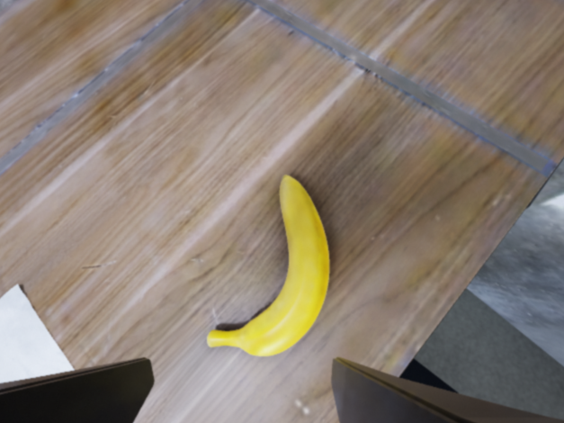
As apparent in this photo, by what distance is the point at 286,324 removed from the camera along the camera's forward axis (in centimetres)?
17.3

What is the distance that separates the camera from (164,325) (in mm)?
215

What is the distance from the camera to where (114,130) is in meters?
0.28

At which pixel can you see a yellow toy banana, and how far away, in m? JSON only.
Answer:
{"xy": [296, 293], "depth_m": 0.177}

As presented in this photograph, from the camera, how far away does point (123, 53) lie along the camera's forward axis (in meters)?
0.31

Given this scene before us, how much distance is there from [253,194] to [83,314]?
0.680 ft

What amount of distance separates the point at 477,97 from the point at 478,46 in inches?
2.85

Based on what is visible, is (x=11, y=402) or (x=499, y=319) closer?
(x=11, y=402)

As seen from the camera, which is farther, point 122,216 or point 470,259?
point 122,216

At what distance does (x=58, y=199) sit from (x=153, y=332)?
0.641 feet

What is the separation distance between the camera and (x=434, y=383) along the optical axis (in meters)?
0.34

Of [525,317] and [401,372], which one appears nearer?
[401,372]

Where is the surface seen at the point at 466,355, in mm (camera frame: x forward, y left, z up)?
(912, -747, -586)

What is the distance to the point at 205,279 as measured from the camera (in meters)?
0.22

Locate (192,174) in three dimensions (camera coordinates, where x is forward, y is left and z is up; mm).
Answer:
(255, 102, 42)

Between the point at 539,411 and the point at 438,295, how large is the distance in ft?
4.10

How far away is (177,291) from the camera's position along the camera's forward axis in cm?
22.2

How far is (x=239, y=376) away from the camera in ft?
0.65
